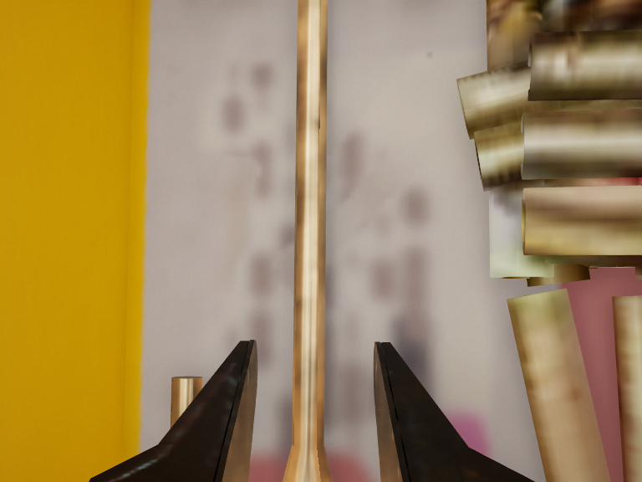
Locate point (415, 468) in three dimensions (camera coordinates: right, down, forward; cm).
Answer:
(0.9, 2.1, 6.6)

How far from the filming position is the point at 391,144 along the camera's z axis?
0.110 m

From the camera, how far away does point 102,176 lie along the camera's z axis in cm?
11.1

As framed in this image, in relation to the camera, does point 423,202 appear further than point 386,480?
Yes

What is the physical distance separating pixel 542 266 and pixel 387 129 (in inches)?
1.29

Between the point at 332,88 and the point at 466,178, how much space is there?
0.026m

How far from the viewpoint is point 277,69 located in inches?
4.52

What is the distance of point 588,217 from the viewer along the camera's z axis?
0.274ft

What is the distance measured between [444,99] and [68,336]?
0.065 m

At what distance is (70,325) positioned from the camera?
10.2 cm

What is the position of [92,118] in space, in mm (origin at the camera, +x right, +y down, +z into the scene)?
(-35, -19, 109)

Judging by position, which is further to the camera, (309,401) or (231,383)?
(309,401)

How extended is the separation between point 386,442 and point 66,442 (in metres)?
0.049

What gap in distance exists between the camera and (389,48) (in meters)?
0.111

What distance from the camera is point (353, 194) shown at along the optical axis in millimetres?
110

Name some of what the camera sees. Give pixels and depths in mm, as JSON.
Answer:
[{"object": "brass sleeve", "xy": [563, 232], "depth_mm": 84}, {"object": "long gold rod", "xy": [309, 382], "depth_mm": 103}]

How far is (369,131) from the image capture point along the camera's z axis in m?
0.111
